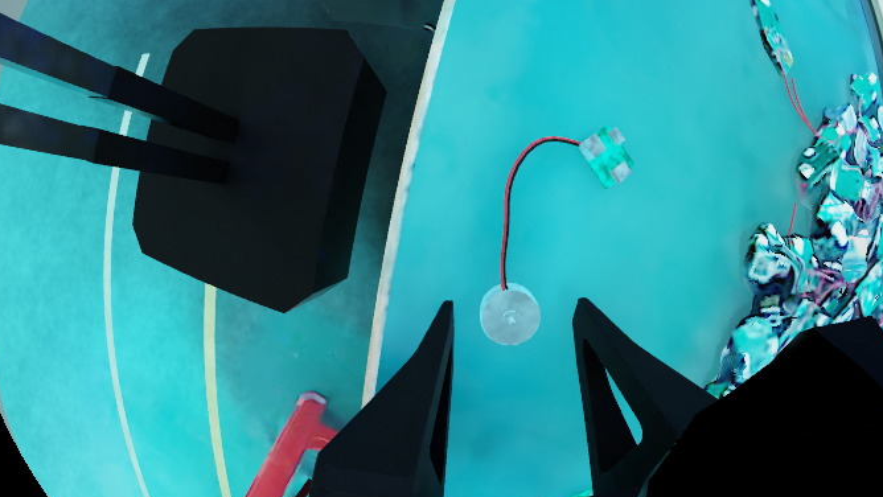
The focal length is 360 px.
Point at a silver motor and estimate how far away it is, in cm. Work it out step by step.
Location: (512, 307)
Edges: (480, 313), (540, 313)
Apparent size = 540 - 480 = 60 px
Real size ≈ 2.4 cm
Distance from the camera = focal length · real size / apparent size = 360 · 2.4 / 60 = 14.4 cm
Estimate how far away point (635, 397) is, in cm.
7.2
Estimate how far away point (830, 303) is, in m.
0.115
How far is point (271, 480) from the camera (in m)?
0.517
